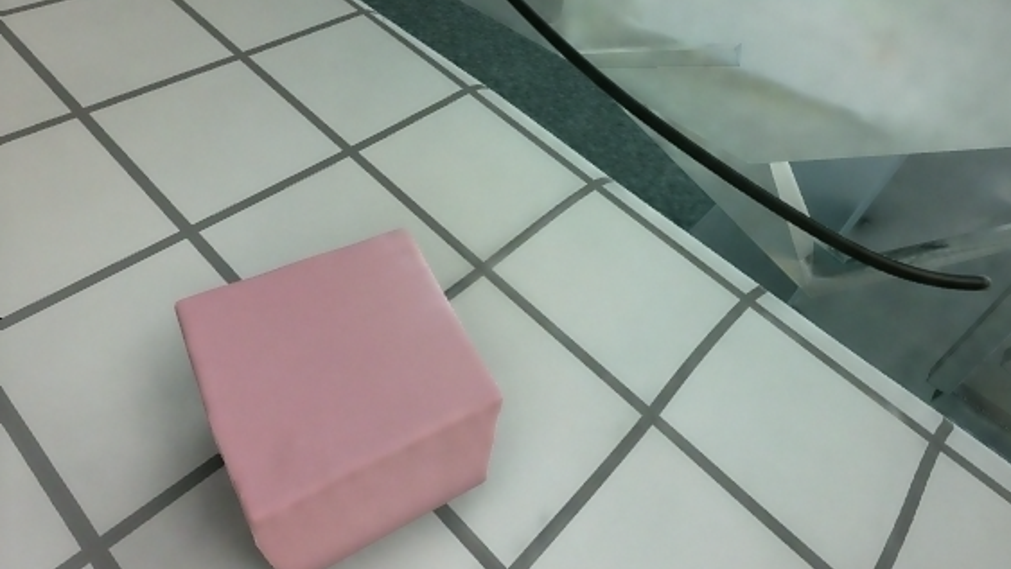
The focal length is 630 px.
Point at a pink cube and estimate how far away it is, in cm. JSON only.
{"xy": [306, 415], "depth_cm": 8.0}
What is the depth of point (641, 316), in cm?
13.9
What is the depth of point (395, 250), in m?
0.10
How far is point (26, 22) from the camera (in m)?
0.17
